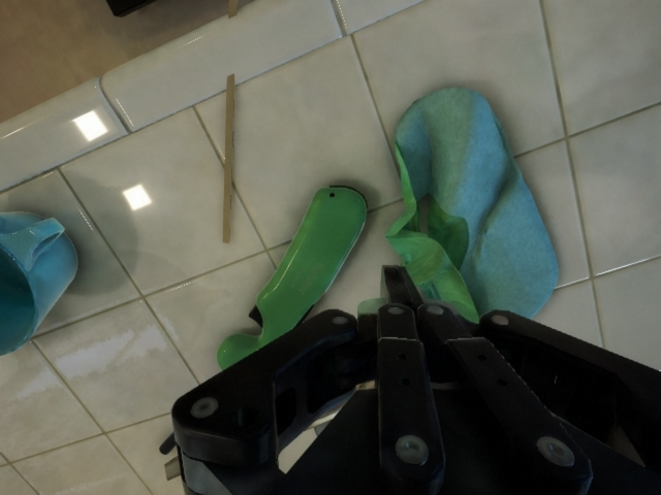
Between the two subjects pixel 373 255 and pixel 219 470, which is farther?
pixel 373 255

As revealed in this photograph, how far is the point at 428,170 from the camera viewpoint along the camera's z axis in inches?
10.45

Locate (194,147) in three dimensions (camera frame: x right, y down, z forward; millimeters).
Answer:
(-95, -69, 269)

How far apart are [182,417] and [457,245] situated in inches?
9.02

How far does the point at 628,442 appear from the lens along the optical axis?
8.7 cm

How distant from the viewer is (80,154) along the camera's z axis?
27.1 cm

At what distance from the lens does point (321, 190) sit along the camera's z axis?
0.857ft

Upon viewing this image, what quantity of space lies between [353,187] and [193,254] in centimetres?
13.3

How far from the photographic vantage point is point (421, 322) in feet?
0.395

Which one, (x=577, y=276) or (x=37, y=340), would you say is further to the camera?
(x=37, y=340)

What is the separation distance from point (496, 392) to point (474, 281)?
21.8 centimetres

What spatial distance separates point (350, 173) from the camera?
0.895ft

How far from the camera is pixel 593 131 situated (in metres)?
0.259

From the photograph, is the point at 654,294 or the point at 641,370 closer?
the point at 641,370

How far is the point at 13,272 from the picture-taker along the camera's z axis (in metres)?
0.300

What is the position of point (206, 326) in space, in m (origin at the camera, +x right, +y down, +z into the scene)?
(-0.103, 0.066, 0.321)

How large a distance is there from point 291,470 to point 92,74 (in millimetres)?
1340
